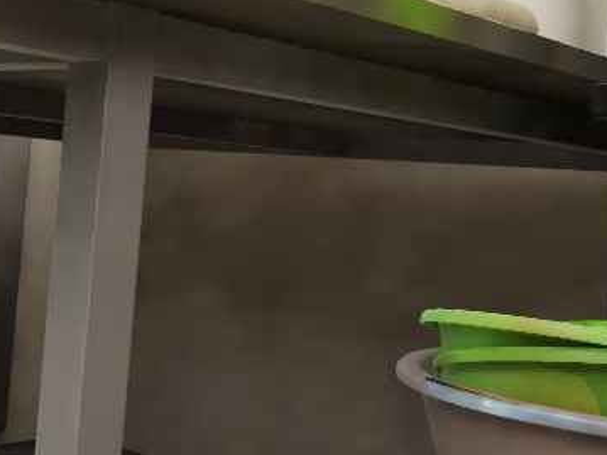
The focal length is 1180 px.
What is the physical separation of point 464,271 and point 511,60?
3.625ft

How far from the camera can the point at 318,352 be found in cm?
205.5

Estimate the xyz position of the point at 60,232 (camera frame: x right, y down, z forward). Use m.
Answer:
(-0.139, 0.003, 0.671)

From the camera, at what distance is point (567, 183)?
5.721 feet

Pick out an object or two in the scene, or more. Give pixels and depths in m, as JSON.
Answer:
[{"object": "green plastic basin", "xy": [448, 322], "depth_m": 0.586}]

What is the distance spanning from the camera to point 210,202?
224.8 cm

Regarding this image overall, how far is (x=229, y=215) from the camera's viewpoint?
221.3 cm

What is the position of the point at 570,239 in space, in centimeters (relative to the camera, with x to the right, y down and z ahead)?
(39.3, 1.7, 173.8)

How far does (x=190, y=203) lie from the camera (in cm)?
228.5

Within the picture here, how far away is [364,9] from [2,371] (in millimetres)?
2151

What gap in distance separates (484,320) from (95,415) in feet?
0.77

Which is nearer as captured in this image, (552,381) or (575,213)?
(552,381)

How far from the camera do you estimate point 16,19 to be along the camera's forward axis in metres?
0.60

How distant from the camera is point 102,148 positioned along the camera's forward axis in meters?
0.65

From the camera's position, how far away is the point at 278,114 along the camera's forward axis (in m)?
1.49

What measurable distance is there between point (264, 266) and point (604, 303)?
67.5 centimetres
